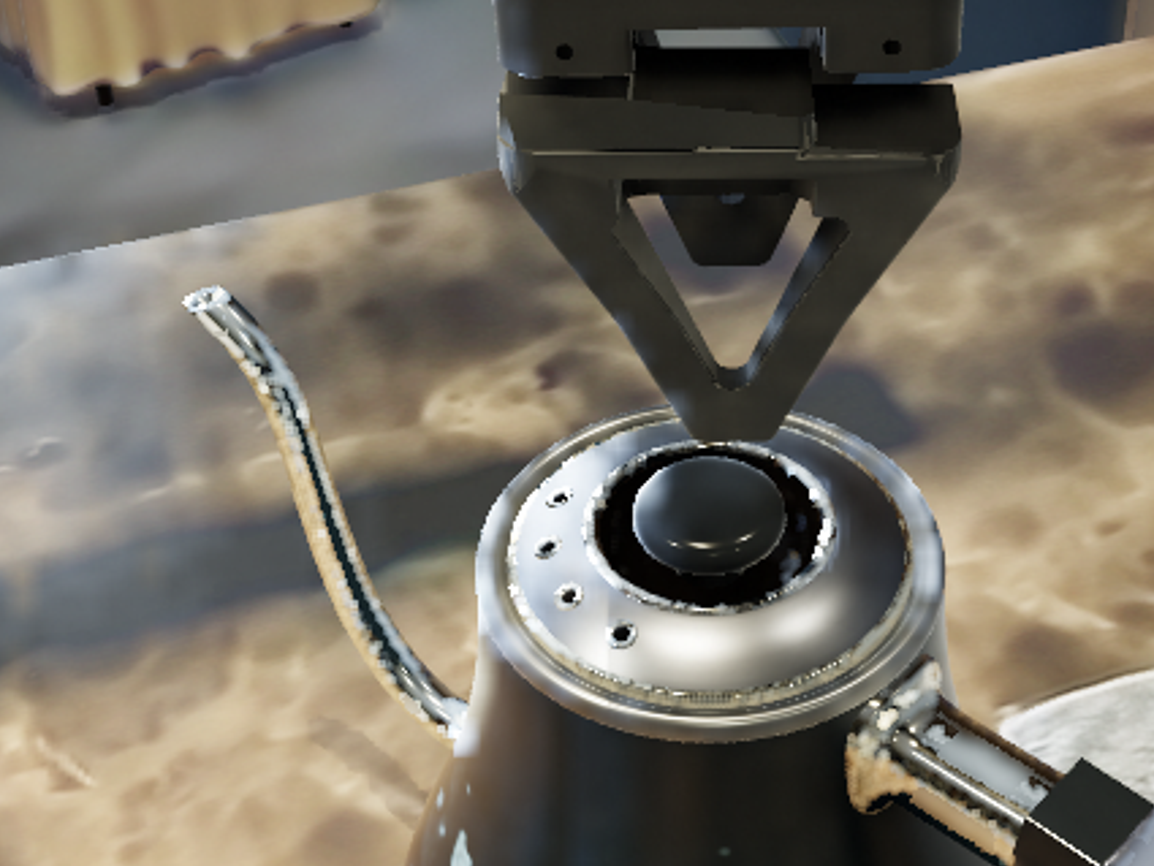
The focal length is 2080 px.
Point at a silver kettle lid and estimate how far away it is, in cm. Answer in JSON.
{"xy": [701, 614], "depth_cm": 38.3}
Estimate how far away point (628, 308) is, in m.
0.33
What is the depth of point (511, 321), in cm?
74.4
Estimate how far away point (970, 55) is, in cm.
228.7
